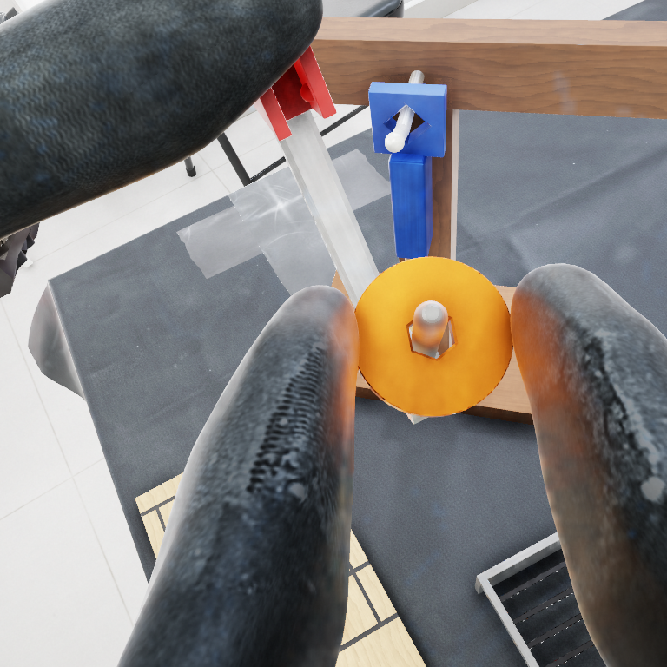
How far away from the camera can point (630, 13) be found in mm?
592

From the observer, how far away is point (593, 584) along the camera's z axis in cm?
6.8

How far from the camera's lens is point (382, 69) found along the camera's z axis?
239 mm

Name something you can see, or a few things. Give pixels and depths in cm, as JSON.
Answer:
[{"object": "orange disc", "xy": [418, 277], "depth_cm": 10.6}, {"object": "beer tap", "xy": [524, 558], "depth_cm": 32.5}]

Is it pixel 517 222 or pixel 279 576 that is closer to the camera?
pixel 279 576

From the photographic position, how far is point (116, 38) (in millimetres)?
102

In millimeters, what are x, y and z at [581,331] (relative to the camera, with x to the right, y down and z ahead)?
(28, 0, 74)

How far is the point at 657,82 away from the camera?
8.55 inches

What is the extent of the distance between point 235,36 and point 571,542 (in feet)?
0.30

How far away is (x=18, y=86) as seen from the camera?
0.329 ft

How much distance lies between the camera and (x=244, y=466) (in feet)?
0.20

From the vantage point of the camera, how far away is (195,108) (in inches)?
4.37

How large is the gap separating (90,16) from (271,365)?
0.07 m

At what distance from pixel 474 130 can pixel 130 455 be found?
1.201 ft

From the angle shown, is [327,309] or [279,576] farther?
[327,309]

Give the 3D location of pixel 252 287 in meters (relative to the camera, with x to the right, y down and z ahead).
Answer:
(-0.059, -0.034, 0.478)

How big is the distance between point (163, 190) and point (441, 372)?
1.70 m

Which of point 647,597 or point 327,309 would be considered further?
point 327,309
